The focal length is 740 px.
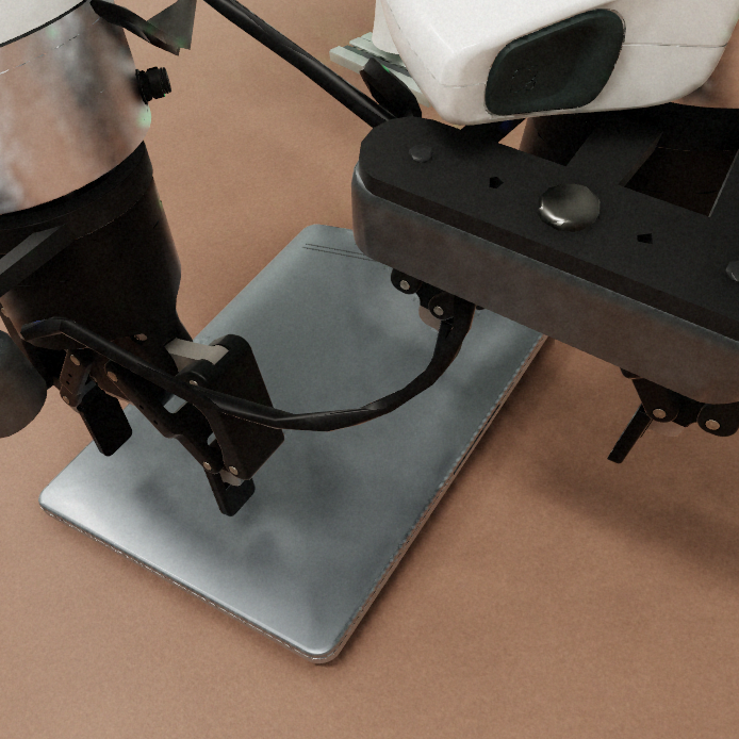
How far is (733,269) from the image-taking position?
19.0 centimetres

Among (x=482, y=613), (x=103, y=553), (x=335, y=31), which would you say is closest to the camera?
(x=482, y=613)

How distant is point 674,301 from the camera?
18.9 cm

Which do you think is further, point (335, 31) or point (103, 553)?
point (335, 31)

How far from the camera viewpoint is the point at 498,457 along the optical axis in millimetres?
409

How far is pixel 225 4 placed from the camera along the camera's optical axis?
0.775 ft

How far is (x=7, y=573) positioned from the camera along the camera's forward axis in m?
0.387

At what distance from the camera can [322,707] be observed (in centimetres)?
31.2

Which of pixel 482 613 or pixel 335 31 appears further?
pixel 335 31

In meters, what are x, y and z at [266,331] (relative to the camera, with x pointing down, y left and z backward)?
(-0.023, 0.070, -0.491)

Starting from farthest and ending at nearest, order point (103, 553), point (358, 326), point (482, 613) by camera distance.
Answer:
point (358, 326) → point (103, 553) → point (482, 613)

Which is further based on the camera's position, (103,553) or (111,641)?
(103,553)

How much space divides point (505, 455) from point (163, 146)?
54.7 cm

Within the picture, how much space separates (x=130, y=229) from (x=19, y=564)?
0.235m

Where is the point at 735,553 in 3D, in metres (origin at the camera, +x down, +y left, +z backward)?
(0.085, -0.161, -0.351)

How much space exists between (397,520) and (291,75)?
64.2cm

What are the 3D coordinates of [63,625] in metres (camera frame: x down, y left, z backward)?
(0.135, 0.161, -0.357)

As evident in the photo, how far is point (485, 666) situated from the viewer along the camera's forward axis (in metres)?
0.320

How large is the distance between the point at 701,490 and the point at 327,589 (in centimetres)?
18.7

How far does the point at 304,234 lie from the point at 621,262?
0.404m

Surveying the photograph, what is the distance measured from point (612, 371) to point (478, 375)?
0.252ft

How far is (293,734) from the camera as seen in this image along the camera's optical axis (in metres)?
0.304

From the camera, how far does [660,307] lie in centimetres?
19.2
